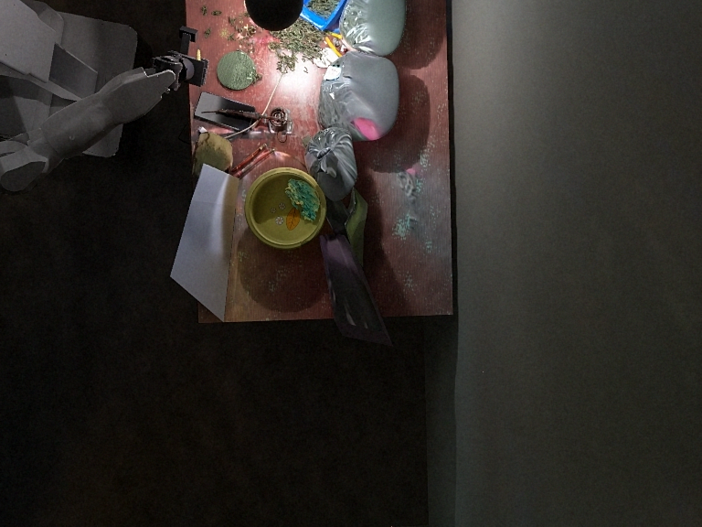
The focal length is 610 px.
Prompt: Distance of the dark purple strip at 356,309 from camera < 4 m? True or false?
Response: true

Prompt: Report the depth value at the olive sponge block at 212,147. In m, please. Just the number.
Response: 1.8

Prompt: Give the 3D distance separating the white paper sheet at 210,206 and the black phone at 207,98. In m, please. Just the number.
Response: 0.3

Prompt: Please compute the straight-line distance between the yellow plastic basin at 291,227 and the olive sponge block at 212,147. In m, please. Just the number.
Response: 0.3

